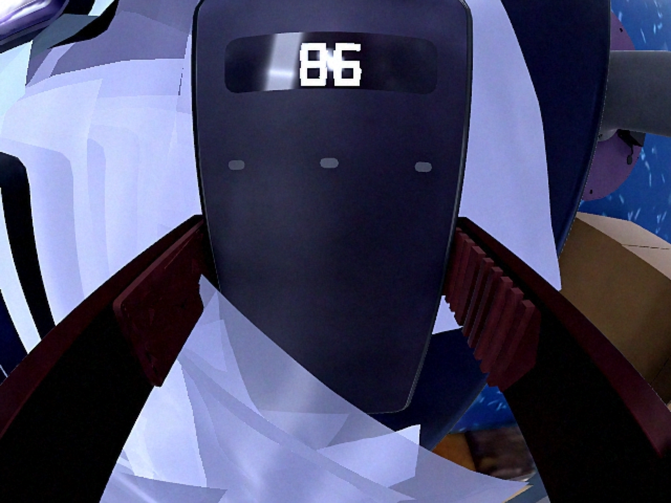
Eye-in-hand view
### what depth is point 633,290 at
~49.6 centimeters

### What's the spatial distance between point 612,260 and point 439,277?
~96.3 centimeters

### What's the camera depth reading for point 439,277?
~7.4 centimeters

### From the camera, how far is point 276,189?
~6.4 centimeters

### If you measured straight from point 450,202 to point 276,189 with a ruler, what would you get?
~4.1 centimeters

